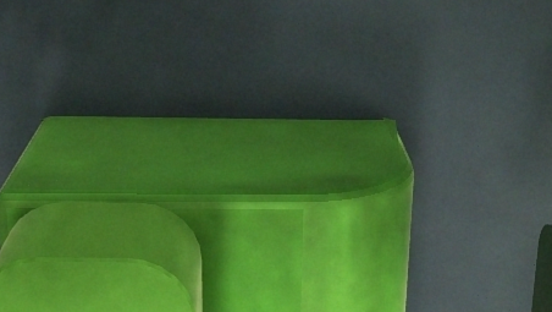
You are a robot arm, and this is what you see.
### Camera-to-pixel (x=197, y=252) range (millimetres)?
145 millimeters

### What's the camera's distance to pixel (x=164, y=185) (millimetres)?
149 millimeters

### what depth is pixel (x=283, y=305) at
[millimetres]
152 millimeters

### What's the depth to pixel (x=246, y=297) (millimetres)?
151 millimeters

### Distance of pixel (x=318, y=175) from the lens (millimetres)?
154 millimeters

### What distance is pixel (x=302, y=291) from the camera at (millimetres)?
151 millimeters

